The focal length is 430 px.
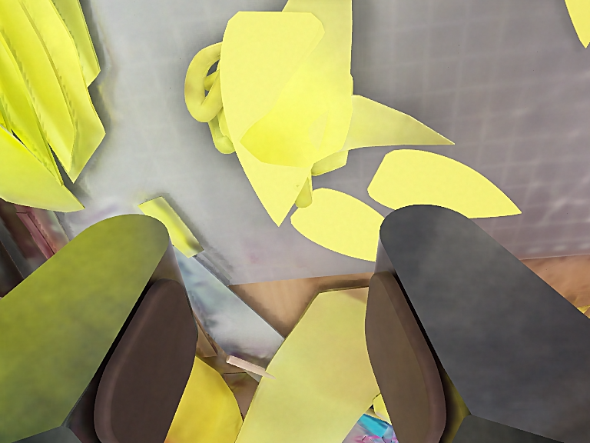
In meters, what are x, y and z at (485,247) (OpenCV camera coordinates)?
(0.037, 0.005, 0.083)

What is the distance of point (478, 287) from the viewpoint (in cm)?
7.6

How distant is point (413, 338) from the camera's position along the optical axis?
0.230ft

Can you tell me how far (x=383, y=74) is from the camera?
0.422ft

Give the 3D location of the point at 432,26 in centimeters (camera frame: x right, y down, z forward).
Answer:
(3.9, -5.4, 12.0)

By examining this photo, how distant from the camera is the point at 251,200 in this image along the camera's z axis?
0.159 meters

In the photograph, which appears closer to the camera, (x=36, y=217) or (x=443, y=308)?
(x=443, y=308)

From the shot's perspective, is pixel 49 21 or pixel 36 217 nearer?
pixel 49 21

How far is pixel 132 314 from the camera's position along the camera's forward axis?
0.247ft

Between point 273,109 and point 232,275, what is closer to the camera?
point 273,109

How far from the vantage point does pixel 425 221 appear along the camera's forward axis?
0.294 ft

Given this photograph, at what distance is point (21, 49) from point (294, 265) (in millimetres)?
119

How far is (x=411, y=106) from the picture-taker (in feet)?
0.444

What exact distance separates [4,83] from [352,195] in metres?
0.112

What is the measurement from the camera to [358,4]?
0.381 ft

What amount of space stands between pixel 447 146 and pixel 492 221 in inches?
1.65

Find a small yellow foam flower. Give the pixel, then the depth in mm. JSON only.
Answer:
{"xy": [313, 77], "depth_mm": 97}

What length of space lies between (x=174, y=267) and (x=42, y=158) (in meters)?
0.075
